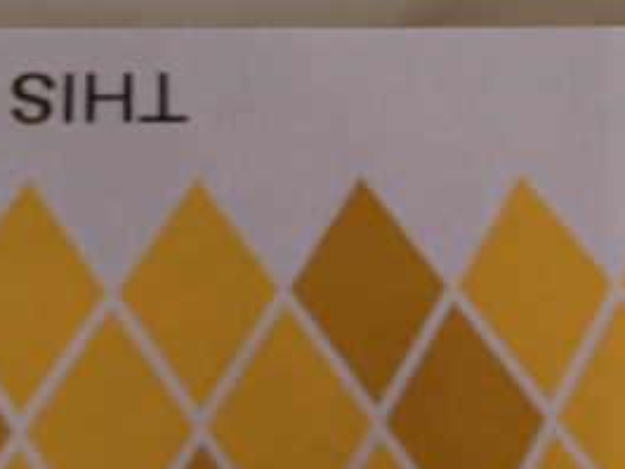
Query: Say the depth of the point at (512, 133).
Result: about 19.4 centimeters
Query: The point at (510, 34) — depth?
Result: about 20.3 centimeters
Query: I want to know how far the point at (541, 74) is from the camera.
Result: about 19.9 centimeters
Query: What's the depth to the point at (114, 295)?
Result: about 17.9 centimeters
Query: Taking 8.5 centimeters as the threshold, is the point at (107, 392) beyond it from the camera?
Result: yes
